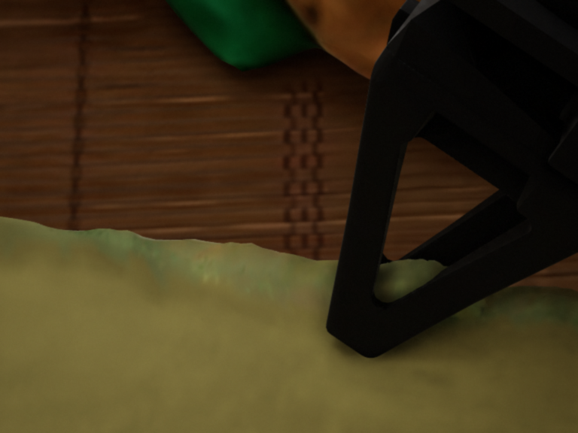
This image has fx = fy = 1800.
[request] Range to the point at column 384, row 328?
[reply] 44.7 cm
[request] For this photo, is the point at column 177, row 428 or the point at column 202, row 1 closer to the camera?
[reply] the point at column 177, row 428
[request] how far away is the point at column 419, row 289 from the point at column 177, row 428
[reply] 7.0 cm
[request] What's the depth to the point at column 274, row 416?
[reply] 44.7 cm
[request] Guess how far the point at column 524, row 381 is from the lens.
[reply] 44.0 cm
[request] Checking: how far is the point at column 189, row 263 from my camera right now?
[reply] 47.1 cm
